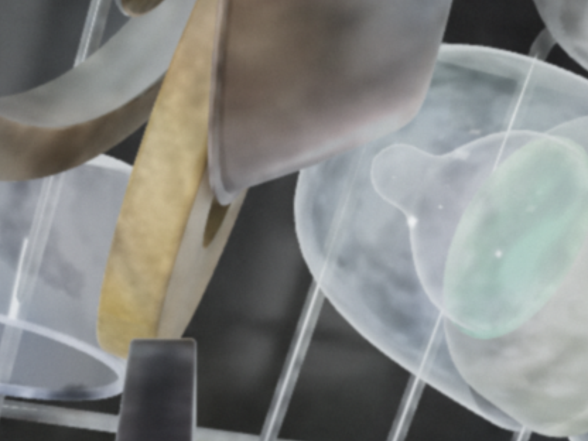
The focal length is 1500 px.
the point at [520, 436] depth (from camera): 34.5 cm
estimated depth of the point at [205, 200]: 23.1 cm
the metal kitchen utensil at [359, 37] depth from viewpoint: 19.7 cm
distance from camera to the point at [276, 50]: 19.4 cm
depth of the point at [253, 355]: 38.0 cm
